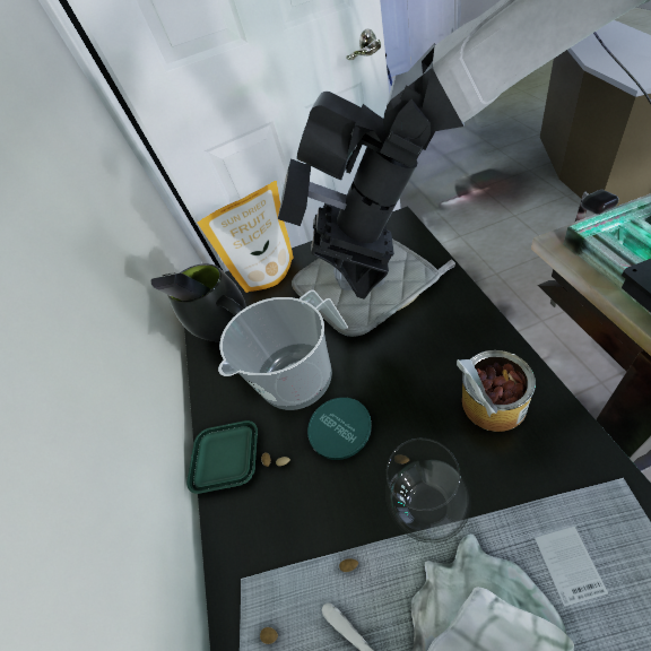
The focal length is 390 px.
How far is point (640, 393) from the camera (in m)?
0.639
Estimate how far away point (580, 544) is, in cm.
41.0
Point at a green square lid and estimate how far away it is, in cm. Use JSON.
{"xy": [227, 469], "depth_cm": 51.5}
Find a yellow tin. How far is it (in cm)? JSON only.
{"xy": [514, 413], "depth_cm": 46.4}
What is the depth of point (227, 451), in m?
0.532
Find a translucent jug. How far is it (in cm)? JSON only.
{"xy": [300, 366], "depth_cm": 47.3}
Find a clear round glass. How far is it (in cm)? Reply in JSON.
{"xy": [419, 474], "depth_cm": 46.5}
